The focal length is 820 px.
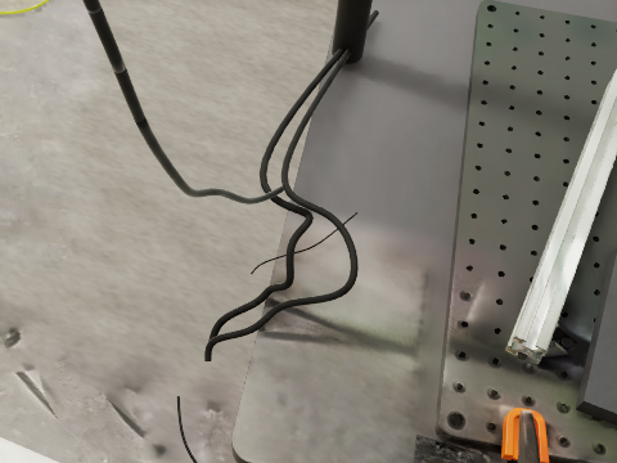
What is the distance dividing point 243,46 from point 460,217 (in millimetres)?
1316

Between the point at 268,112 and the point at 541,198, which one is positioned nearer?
the point at 541,198

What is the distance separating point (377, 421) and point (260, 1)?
1552 millimetres

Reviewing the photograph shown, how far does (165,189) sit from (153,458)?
54.9cm

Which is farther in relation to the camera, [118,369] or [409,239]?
[118,369]

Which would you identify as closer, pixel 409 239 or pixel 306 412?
pixel 306 412

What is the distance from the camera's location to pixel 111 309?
1.523 m

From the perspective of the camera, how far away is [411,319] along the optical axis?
0.638 metres

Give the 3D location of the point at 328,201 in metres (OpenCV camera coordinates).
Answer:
(0.017, -0.026, 0.694)

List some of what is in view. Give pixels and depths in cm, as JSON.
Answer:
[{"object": "hanging cord", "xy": [332, 295], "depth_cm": 59.0}]

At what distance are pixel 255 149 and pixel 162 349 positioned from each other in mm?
485

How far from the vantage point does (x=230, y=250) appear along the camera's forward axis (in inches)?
63.23

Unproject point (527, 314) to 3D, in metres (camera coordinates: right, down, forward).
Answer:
(0.161, 0.061, 0.601)

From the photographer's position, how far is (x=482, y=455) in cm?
58.2

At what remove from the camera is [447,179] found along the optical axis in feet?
2.346

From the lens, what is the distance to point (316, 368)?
0.611 metres

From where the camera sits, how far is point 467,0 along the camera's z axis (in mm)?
841

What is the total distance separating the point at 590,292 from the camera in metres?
0.644
